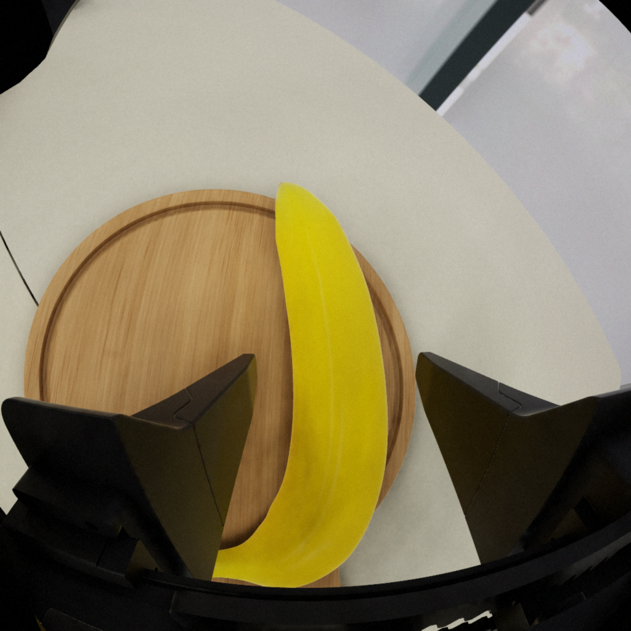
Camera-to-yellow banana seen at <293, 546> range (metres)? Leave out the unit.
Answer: 0.088
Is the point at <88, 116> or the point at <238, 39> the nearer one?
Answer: point at <88, 116>
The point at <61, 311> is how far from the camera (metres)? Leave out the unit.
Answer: 0.113
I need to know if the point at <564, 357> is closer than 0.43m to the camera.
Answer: yes
